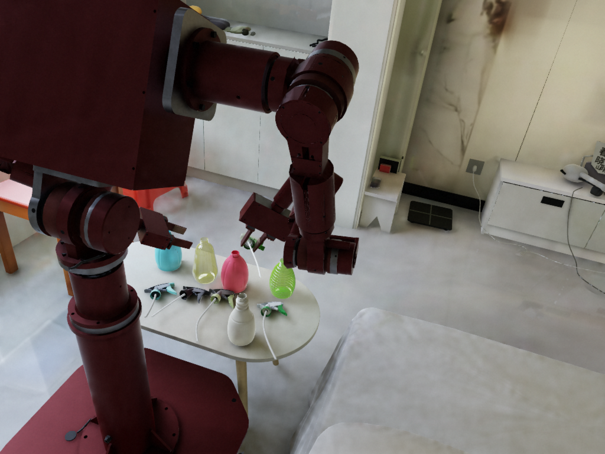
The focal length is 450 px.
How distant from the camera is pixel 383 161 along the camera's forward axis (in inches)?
106.22

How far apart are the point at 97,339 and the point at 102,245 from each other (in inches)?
9.88

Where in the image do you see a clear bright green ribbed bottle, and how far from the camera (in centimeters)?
(283,284), 142.7 centimeters

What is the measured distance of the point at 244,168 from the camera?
276.3 cm

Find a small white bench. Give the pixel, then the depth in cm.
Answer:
[386, 198], 246.3 cm

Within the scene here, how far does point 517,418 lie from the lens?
1.134 m

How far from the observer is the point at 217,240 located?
240.1 centimetres

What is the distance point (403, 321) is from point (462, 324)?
75.0 centimetres

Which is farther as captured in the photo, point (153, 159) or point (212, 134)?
point (212, 134)

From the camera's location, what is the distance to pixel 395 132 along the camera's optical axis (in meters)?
2.636

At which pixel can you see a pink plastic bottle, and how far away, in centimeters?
[231,269], 142.3 centimeters

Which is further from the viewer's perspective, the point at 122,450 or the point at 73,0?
the point at 122,450

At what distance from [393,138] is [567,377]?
5.543ft

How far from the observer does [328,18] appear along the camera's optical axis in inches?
101.20

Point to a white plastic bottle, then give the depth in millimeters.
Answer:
[240, 337], 1256 millimeters

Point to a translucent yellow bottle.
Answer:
(201, 274)

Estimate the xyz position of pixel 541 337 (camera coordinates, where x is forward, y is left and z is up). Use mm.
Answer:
(2013, -1067, -492)

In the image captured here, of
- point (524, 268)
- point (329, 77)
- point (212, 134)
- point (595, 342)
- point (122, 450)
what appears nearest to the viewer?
point (329, 77)

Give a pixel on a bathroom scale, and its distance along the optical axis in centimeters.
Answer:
(429, 214), 278.9 centimeters

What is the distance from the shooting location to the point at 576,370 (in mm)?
1307

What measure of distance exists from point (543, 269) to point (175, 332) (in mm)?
2034

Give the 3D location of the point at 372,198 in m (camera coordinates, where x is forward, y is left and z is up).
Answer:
(2.535, -0.394, 0.161)

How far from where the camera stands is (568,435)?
1.106 metres
